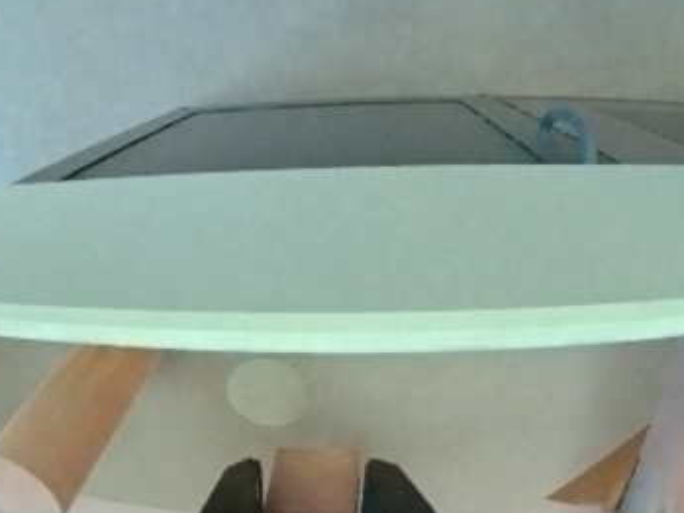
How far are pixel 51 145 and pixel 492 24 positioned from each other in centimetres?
57.2

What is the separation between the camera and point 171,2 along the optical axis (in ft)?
1.81

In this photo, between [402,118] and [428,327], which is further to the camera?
[402,118]

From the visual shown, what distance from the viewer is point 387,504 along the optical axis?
143 millimetres

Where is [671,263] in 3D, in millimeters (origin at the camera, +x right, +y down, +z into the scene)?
(70, 2, 100)

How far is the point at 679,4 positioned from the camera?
1.712ft

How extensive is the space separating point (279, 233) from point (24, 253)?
0.07m

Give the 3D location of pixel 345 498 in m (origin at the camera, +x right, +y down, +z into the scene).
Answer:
(0.003, 0.077, 0.159)

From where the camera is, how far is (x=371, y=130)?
374 mm

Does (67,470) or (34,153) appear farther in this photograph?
(34,153)

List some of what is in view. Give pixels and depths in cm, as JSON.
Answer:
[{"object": "tall wooden cylinder", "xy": [93, 404], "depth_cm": 14.4}]

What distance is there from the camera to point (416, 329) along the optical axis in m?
0.09

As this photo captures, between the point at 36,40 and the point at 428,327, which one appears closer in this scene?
the point at 428,327

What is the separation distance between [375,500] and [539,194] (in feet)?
0.32

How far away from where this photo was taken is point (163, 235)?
0.417 ft

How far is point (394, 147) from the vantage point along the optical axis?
314mm

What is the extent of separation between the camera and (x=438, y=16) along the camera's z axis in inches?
21.69

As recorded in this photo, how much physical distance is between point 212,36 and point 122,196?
1.556 ft
